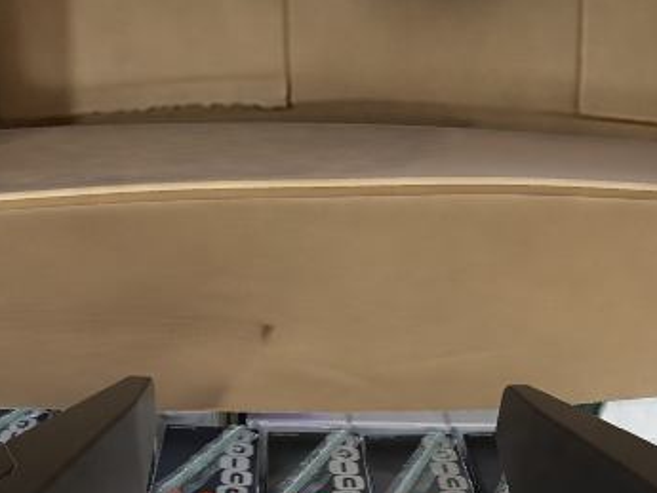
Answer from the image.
Q1. how far away is the spot at pixel (69,136) from the camera in this shot
Answer in cm. Number only.
A1. 24.4

Q2. What's the depth of the spot at pixel (437,288) in this frame? Answer in cm. Number only.
A2. 18.8

Q3. Which is further into the scene, the spot at pixel (229,299) or the spot at pixel (77,394)?
A3. spot at pixel (77,394)

Q4. Which is nearer to us in this shot, the spot at pixel (120,398) or the spot at pixel (58,84)?
A4. spot at pixel (120,398)

Q5. Tell me how far into the scene the spot at pixel (488,250) sits, measured from the camera. Answer in cm. Number only.
A5. 17.5

